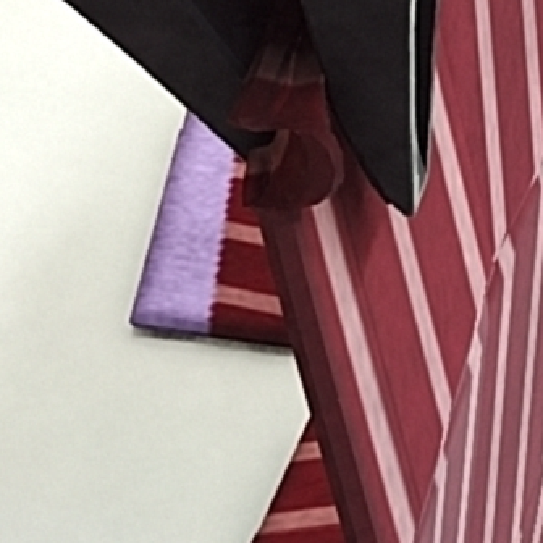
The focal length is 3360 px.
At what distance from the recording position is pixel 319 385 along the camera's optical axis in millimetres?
395

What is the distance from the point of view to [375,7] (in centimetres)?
36.8

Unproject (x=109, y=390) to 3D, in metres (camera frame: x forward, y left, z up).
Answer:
(0.762, 0.037, -0.027)

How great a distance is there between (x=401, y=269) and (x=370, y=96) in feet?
0.157

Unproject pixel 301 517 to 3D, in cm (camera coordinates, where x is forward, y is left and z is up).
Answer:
(71.4, -0.6, -5.2)

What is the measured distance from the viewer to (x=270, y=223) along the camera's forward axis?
0.382 meters

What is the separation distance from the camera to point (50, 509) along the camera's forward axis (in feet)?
2.381

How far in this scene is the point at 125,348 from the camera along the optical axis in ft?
2.544

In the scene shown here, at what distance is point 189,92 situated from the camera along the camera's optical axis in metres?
0.386

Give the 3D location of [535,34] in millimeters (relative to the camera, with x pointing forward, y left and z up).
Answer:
(503, -40, 36)

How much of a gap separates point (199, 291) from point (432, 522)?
34.2 cm

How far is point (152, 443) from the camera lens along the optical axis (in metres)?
0.746

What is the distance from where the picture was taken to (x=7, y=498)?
2.389 ft

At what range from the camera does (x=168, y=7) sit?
37.3 cm
